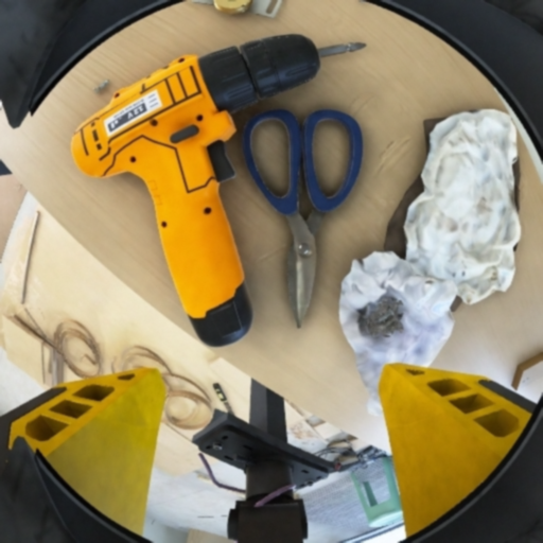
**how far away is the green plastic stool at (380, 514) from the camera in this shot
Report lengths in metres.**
1.194 metres.

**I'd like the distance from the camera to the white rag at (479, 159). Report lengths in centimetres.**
18.7 centimetres.

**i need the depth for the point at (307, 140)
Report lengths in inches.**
7.3 inches.

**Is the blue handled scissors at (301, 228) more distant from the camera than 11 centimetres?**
Yes.

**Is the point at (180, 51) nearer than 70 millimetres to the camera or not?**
No.

